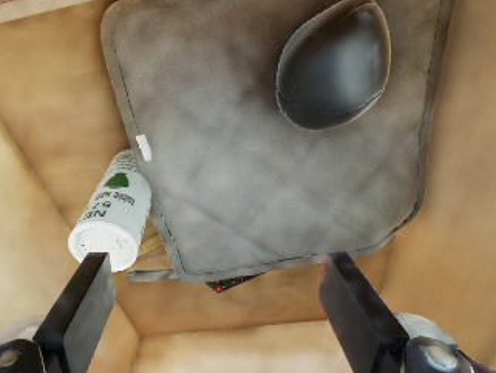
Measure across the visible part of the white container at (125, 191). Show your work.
Actual span: about 3.9 cm
Edge pixels: (91, 198), (143, 228)
Span in the image = sqrt((143 - 91)^2 + (228 - 198)^2) = 60 px
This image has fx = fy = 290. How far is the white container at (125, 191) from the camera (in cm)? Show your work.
Depth = focal length * actual span / span in the image = 290 * 3.9 / 60 = 18.9 cm
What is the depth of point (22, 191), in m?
0.243
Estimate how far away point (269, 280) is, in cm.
34.5
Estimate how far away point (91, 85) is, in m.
0.215
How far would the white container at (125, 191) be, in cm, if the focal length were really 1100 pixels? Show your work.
Depth = focal length * actual span / span in the image = 1100 * 3.9 / 60 = 71.5 cm
